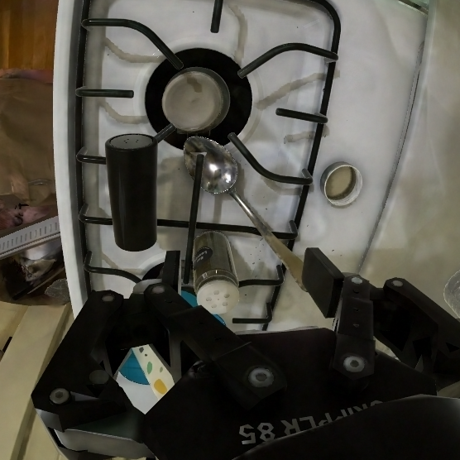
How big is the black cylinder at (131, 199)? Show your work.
Actual size ≈ 9.6 cm
Opposite edges: (131, 133), (131, 251)
Size in the image = 251 - 133 = 118 px
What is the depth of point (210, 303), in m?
0.280
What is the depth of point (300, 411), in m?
0.064
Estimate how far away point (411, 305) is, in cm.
10.3
